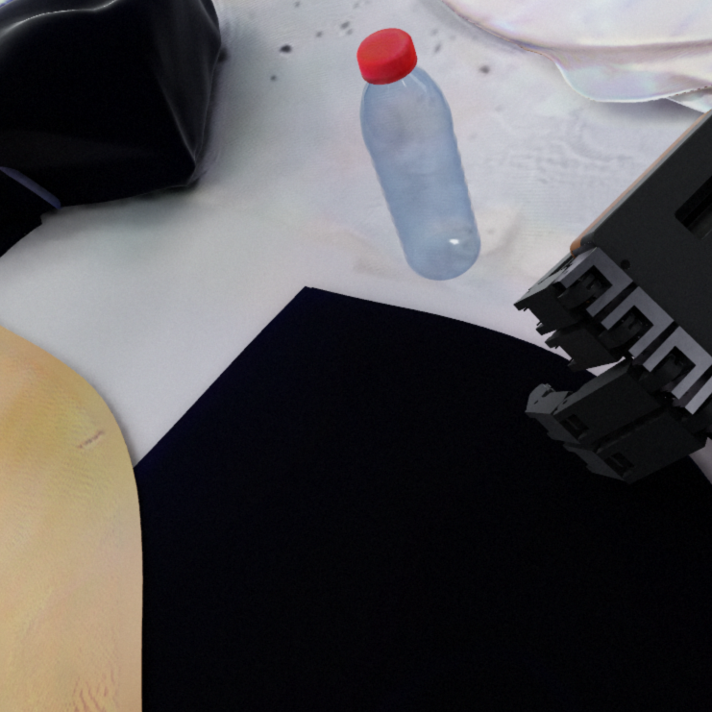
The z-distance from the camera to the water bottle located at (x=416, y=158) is 573 millimeters.
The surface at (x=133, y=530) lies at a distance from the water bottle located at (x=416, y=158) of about 359 millimeters.
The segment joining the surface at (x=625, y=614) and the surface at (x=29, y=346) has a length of 582 millimeters.
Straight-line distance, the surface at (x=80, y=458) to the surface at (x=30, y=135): 324 millimeters.
